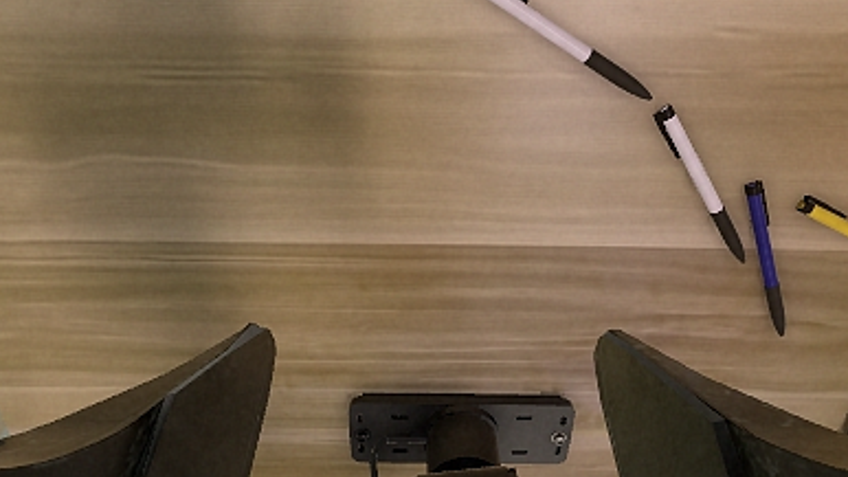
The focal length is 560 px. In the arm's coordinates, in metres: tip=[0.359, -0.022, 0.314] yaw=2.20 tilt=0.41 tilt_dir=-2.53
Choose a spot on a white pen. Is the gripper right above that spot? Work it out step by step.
White pen: at (695, 165)
Spot straight below the gripper: (426, 112)
Error right in the image ≈ 0.193 m
Error up in the image ≈ -0.034 m
Image right, in the arm's axes = (cos(yaw), sin(yaw)) = (cos(2.20), sin(2.20)) = (-0.589, 0.808)
Image up, in the arm's axes = (-sin(yaw), cos(yaw)) = (-0.808, -0.589)
Move = error right * image right + error up * image up = 0.193 * (-0.589, 0.808) + (-0.034) * (-0.808, -0.589) = (-0.086, 0.176) m
Goal = tip + move = (0.359, -0.022) + (-0.086, 0.176) = (0.273, 0.154) m
Length of the move = sqrt((-0.086)^2 + 0.176^2) = 0.196 m
Lined up (within 0.02 m)? 0.196 >= 0.02, so no
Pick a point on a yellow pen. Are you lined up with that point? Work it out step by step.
Yellow pen: at (833, 218)
Spot straight below the gripper: (426, 112)
Error right in the image ≈ 0.307 m
Error up in the image ≈ -0.073 m
Image right, in the arm's axes = (cos(yaw), sin(yaw)) = (cos(2.20), sin(2.20)) = (-0.589, 0.808)
Image up, in the arm's axes = (-sin(yaw), cos(yaw)) = (-0.808, -0.589)
Move = error right * image right + error up * image up = 0.307 * (-0.589, 0.808) + (-0.073) * (-0.808, -0.589) = (-0.122, 0.291) m
Goal = tip + move = (0.359, -0.022) + (-0.122, 0.291) = (0.237, 0.269) m
Length of the move = sqrt((-0.122)^2 + 0.291^2) = 0.316 m
Lined up (within 0.02 m)? 0.316 >= 0.02, so no
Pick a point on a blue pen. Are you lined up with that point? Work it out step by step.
Blue pen: at (759, 214)
Spot straight below the gripper: (426, 112)
Error right in the image ≈ 0.249 m
Error up in the image ≈ -0.070 m
Image right, in the arm's axes = (cos(yaw), sin(yaw)) = (cos(2.20), sin(2.20)) = (-0.589, 0.808)
Image up, in the arm's axes = (-sin(yaw), cos(yaw)) = (-0.808, -0.589)
Move = error right * image right + error up * image up = 0.249 * (-0.589, 0.808) + (-0.070) * (-0.808, -0.589) = (-0.090, 0.242) m
Goal = tip + move = (0.359, -0.022) + (-0.090, 0.242) = (0.269, 0.220) m
Length of the move = sqrt((-0.090)^2 + 0.242^2) = 0.258 m
Lined up (within 0.02 m)? 0.258 >= 0.02, so no
